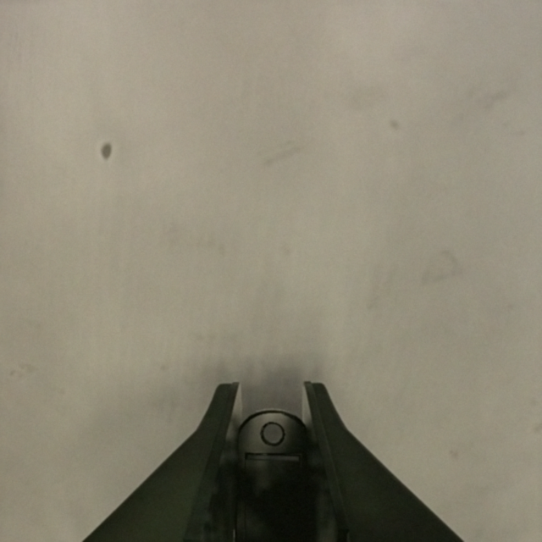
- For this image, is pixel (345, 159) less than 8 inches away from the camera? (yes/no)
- Yes.
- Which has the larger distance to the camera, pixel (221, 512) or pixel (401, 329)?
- Pixel (401, 329).
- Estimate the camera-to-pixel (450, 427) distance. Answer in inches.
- About 7.2 inches.
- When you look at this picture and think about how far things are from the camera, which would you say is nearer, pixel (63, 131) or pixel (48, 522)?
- Pixel (63, 131).
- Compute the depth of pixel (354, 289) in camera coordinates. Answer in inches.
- About 6.5 inches.
